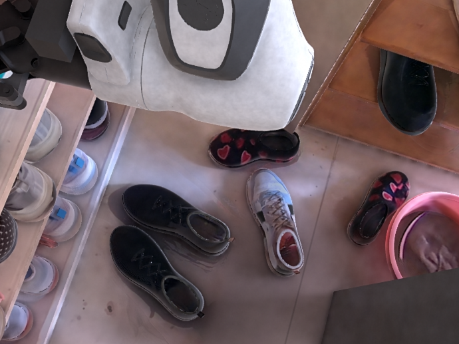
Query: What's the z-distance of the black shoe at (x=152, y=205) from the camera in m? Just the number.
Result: 1.051
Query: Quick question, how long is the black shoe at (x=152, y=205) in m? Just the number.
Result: 0.254
